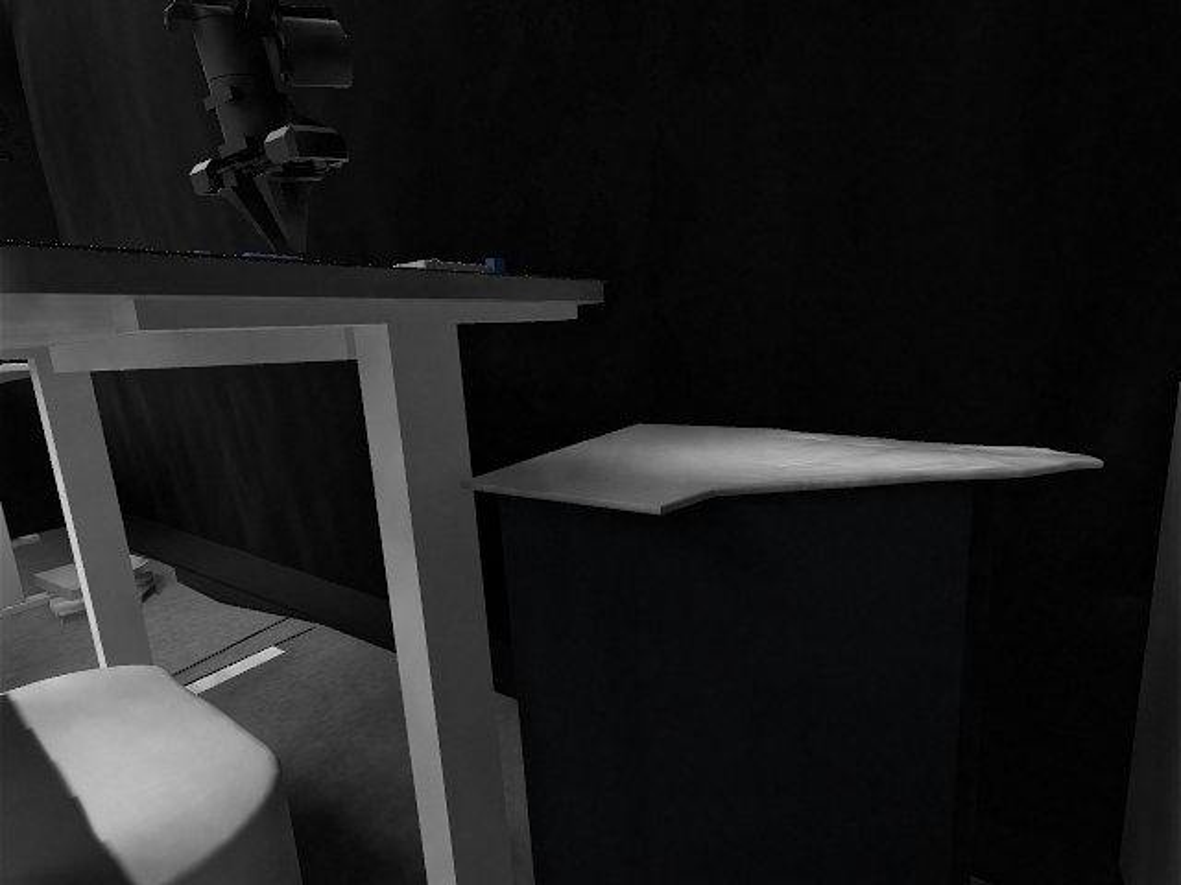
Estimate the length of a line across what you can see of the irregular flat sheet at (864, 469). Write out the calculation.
True size ≈ 52.5 cm
Edge pixels: (500, 469), (1075, 469)
Apparent size = 1075 − 500 = 575 px
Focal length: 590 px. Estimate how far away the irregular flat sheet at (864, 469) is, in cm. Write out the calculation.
Depth = focal length × true size / apparent size = 590 × 52.5 / 575 = 53.9 cm
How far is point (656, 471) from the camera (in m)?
0.570
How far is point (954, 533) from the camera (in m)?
0.518
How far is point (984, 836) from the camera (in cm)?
89.9
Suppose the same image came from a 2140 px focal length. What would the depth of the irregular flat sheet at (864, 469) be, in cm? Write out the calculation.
Depth = focal length × true size / apparent size = 2140 × 52.5 / 575 = 195.4 cm
